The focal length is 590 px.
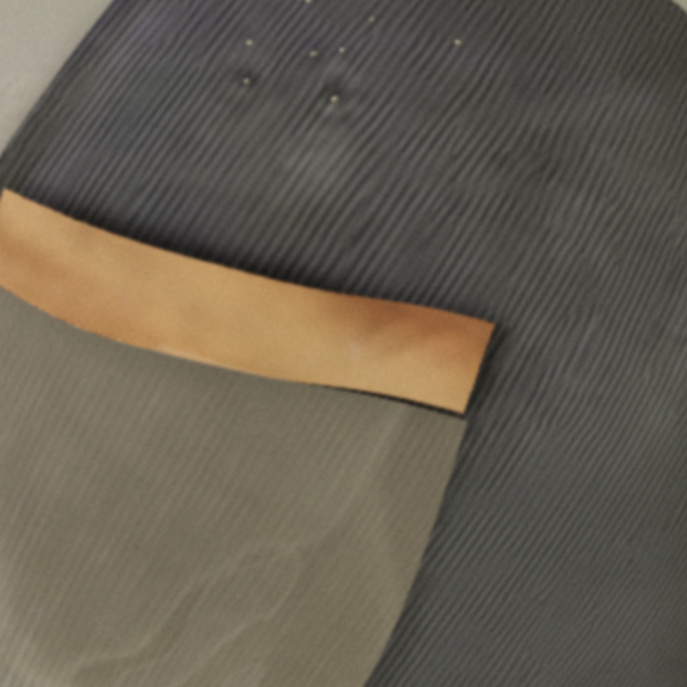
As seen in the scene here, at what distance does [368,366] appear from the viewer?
0.520ft

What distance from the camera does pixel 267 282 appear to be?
151mm

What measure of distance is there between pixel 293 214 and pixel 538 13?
0.109 meters

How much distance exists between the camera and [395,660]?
0.162m

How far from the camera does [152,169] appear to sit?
0.156 meters

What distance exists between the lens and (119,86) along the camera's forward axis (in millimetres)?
155

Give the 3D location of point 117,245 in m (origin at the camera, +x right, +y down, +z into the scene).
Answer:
(-0.059, -0.028, 0.148)

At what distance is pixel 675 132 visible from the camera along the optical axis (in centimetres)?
17.5

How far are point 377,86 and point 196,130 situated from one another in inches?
2.09

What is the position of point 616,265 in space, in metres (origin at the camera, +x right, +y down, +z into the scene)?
(0.085, -0.027, 0.171)

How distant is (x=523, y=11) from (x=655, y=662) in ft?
0.754

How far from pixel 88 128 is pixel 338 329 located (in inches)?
3.69

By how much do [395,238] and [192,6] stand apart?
0.095 metres

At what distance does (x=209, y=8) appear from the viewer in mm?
158

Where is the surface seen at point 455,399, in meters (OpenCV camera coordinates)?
(0.031, 0.015, 0.161)

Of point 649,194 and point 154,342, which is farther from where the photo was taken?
point 649,194

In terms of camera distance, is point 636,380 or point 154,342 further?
point 636,380

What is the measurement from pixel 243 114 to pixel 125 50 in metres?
0.043

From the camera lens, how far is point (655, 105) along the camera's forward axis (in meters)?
0.174

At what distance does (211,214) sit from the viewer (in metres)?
0.158
